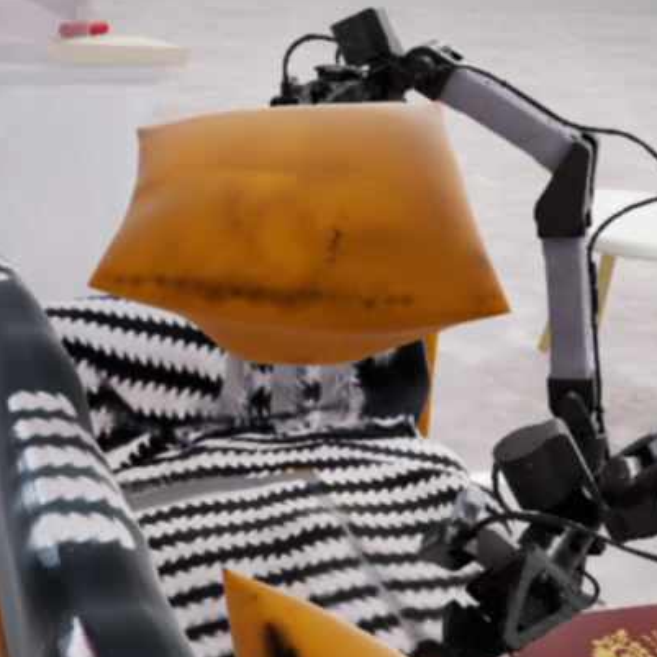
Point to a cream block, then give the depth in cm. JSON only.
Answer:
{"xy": [89, 53], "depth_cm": 222.5}

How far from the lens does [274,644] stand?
1.007 meters

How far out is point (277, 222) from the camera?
1329mm

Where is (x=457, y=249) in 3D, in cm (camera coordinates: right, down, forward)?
(12.4, -7.6, 133.7)

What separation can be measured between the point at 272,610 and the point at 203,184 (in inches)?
19.98

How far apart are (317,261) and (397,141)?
0.252 meters

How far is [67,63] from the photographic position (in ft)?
7.264

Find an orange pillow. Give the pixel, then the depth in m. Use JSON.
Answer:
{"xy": [282, 192], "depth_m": 1.370}

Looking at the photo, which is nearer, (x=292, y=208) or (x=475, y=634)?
(x=475, y=634)

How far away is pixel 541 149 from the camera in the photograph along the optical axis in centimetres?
176.8

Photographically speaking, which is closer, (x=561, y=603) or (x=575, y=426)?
(x=561, y=603)

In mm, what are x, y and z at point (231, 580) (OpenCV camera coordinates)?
(-76, 199, 1098)

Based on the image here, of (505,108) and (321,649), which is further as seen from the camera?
(505,108)

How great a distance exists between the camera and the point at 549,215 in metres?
1.771

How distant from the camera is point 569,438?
4.068 ft

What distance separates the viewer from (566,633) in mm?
1438

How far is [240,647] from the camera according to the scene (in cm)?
106.0

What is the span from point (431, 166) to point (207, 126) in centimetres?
26.5
